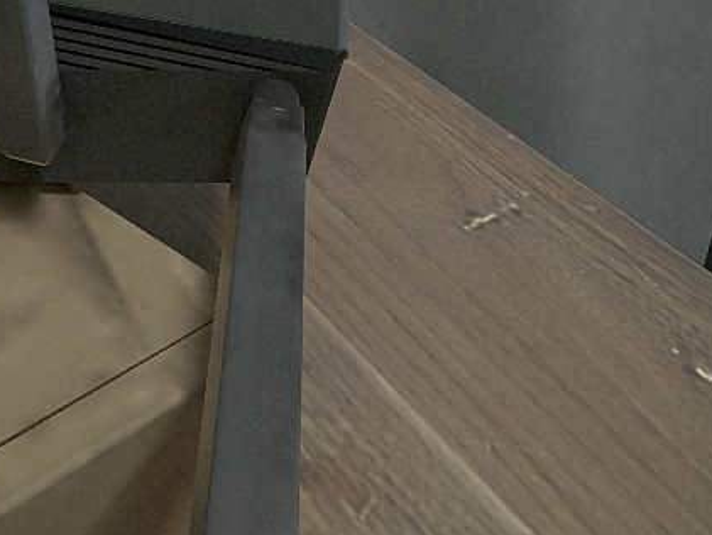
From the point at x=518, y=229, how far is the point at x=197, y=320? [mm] I get 149 mm.
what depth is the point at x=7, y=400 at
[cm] Around 21.3 cm.
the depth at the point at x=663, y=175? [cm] The depth is 136.5 cm.
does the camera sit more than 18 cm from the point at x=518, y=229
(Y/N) Y
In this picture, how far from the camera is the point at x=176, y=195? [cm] About 36.4 cm from the camera.
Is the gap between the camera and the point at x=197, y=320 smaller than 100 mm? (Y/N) N
